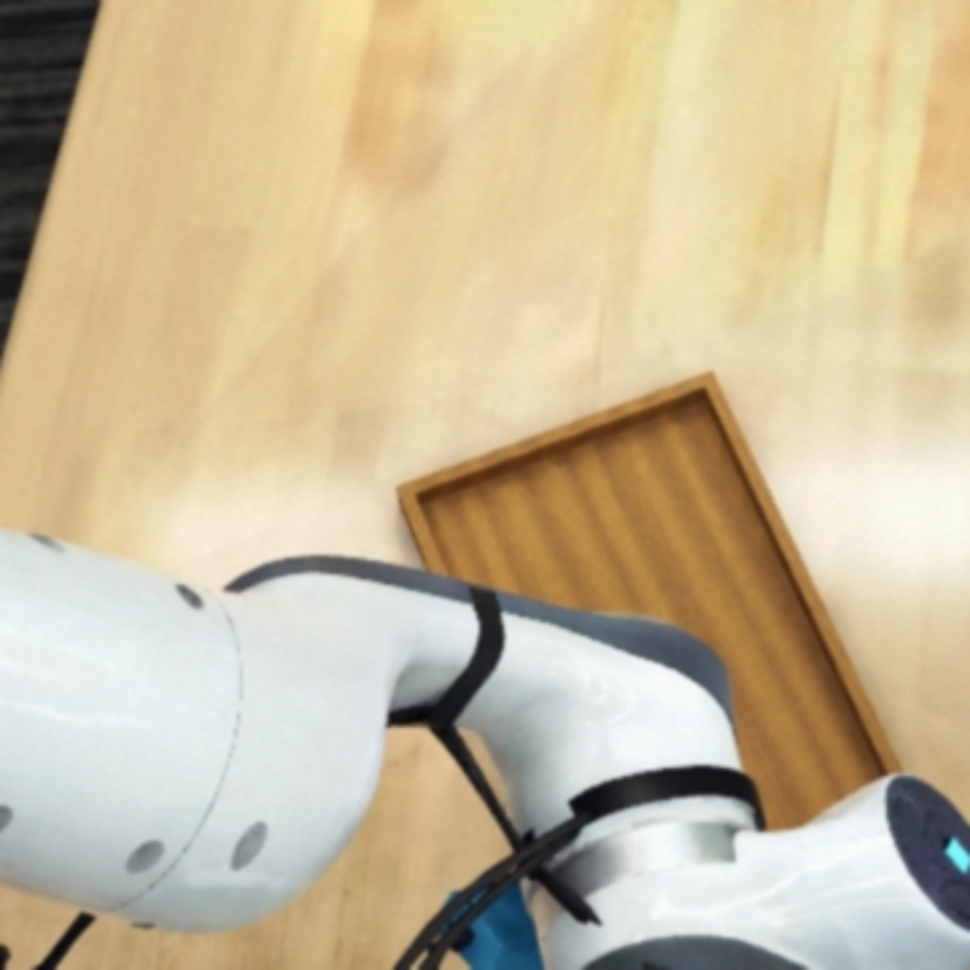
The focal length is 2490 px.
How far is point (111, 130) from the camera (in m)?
1.505
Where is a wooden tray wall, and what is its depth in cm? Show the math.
Pixel: (602, 427)
Endpoints: (409, 494), (705, 386)
Size in pixels = √((705 - 409)² + (494 - 386)²) = 315 px
Actual size ≈ 17.7 cm
Distance from the camera = focal length × actual size / size in pixels = 2490 × 17.7 / 315 = 139.9 cm
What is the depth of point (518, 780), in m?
0.983
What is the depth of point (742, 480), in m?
1.390
